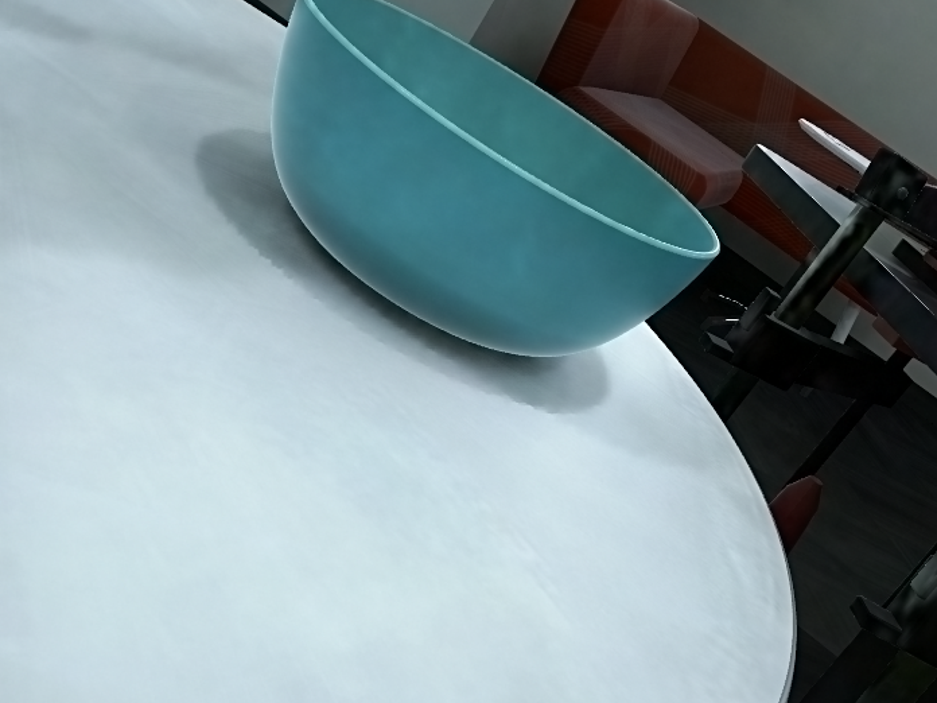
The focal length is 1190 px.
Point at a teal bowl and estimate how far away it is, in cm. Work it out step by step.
Position in the image: (400, 175)
Endpoints: (276, 76), (654, 312)
Span in the image = √((654 - 276)² + (312 - 76)²) = 446 px
Real span ≈ 14.3 cm
Depth = focal length × real span / span in the image = 1190 × 14.3 / 446 = 38.2 cm
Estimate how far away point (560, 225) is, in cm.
34.9
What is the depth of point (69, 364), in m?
0.258
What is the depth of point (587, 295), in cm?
37.0
